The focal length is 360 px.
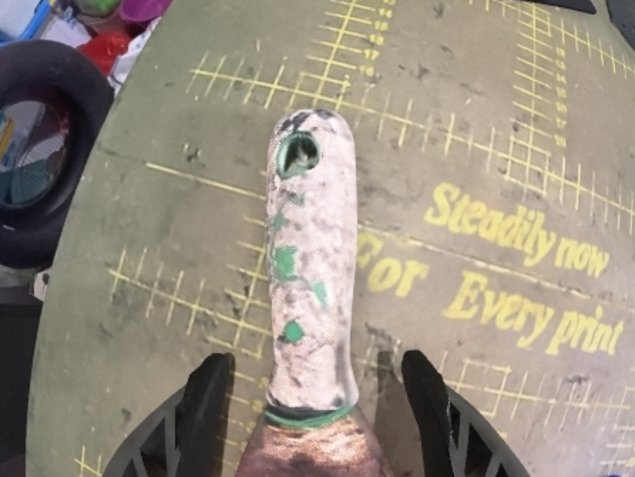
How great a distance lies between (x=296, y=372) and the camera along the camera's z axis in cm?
11.3

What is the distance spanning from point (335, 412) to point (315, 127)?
0.102m

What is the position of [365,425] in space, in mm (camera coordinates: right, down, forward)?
(17, 68, 119)

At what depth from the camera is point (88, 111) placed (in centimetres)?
75.3

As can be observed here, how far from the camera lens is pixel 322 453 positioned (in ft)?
0.386

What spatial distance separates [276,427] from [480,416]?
0.073 meters

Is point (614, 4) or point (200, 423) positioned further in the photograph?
point (614, 4)

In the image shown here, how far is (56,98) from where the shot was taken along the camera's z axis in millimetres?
726

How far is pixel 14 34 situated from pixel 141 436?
1266mm

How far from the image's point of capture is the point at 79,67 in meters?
0.731

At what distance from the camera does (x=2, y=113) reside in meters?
0.813

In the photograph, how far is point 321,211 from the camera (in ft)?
0.391

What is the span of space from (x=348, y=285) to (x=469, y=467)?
6.9 centimetres

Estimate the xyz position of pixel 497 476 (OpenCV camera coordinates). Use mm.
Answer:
(42, 57, 66)

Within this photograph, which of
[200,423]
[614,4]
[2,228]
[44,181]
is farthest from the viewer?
[44,181]

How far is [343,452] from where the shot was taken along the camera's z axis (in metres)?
0.118

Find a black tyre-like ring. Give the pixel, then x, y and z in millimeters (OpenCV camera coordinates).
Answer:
(87, 88), at (-591, -376, 746)
